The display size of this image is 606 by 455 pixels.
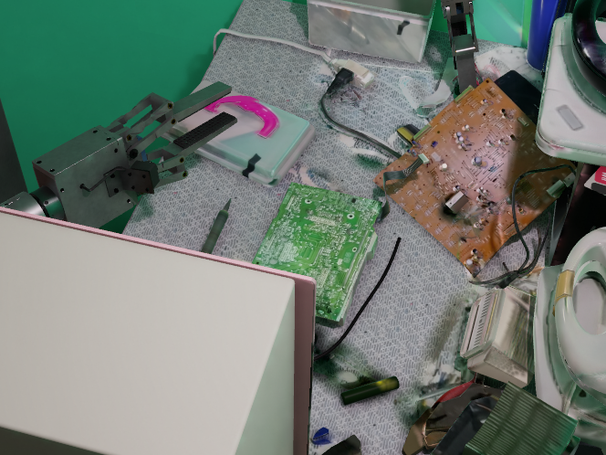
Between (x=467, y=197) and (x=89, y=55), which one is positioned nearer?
(x=467, y=197)

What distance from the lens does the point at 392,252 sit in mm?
1214

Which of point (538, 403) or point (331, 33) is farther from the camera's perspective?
point (331, 33)

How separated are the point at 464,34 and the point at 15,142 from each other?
0.98 metres

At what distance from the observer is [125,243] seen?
2.584ft

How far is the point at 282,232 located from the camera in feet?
4.00

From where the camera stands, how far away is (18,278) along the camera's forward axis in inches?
30.18

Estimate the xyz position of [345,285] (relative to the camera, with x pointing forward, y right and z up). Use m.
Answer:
(1.162, 0.047, -0.064)

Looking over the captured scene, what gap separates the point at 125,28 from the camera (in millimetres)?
1664

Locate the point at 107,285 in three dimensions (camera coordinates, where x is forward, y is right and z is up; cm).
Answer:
(76.3, -14.2, -4.2)

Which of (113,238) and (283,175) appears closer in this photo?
(113,238)

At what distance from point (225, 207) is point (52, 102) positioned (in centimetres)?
73.9

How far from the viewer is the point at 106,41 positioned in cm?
169.8

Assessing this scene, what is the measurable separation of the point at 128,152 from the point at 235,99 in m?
0.33

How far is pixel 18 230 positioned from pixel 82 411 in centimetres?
16.8

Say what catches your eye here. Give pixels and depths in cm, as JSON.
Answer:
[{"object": "green circuit board", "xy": [305, 228], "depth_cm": 122.0}, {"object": "white cord", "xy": [328, 58], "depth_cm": 141.2}, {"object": "heat sink", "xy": [538, 446], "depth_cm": 87.2}]

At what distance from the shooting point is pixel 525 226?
118.6 centimetres

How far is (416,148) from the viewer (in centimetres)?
127.2
